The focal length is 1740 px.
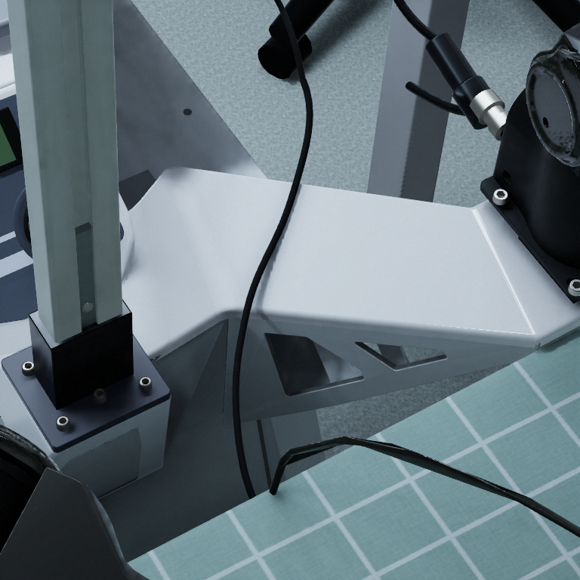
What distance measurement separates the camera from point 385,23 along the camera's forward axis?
7.154 ft

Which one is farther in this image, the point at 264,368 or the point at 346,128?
the point at 346,128

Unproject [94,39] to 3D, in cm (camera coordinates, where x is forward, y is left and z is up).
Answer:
(72.4, 8.1, 10.4)

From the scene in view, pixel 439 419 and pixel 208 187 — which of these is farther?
pixel 208 187

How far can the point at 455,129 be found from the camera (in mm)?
2081

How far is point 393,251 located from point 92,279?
0.794 feet

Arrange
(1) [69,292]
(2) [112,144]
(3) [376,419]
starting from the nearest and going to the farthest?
(2) [112,144]
(1) [69,292]
(3) [376,419]

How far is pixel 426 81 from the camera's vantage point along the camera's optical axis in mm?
1629

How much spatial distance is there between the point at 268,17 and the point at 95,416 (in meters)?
1.319

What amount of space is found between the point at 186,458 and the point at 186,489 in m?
0.044

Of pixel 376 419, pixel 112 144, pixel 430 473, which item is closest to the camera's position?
pixel 112 144

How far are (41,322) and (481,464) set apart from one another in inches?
9.72

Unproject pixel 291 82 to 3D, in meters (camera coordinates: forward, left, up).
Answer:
(2.113, -0.002, 0.251)

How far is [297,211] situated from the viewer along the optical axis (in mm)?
1082

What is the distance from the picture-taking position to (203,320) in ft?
3.460

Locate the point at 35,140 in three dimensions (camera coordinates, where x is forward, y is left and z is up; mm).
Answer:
(755, 110, 65)

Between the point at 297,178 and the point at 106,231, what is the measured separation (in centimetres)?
27.3

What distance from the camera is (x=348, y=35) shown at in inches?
85.26

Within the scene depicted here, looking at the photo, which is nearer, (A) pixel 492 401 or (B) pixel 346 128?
(A) pixel 492 401

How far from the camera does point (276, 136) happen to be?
2060 millimetres

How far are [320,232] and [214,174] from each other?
0.310ft

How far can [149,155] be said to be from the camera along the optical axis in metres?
1.153

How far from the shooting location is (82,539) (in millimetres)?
504
